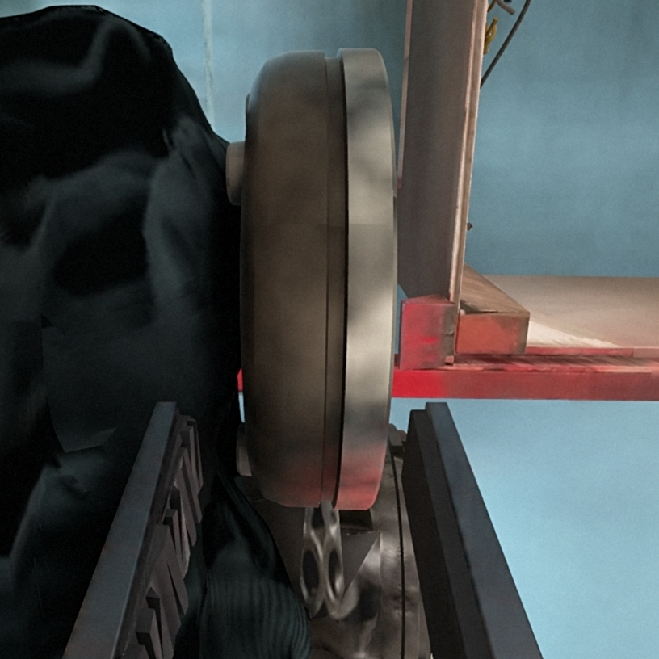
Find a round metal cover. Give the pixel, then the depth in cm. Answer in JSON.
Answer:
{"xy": [285, 176], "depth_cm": 11.3}

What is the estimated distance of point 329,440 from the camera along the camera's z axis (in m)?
0.125

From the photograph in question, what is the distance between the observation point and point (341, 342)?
4.52 inches

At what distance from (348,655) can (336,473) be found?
0.358ft

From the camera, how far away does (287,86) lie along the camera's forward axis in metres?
0.124

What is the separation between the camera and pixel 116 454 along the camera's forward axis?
11.7 cm

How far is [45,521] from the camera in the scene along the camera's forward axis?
0.107 m

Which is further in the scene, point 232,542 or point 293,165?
point 232,542

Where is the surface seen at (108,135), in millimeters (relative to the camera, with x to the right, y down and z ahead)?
(-47, -41, 126)

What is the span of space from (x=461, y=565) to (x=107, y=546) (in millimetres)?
50

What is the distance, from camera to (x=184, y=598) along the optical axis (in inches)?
3.82

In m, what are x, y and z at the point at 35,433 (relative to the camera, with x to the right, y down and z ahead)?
(-0.052, 0.018, 0.104)

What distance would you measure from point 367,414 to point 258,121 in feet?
0.204

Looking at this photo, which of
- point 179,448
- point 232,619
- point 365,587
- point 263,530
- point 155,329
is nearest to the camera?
point 179,448

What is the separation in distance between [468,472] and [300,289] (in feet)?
0.141

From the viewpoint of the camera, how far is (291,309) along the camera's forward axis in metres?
0.112

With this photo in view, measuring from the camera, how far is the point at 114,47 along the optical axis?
12.6 cm

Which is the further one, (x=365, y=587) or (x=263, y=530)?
(x=365, y=587)
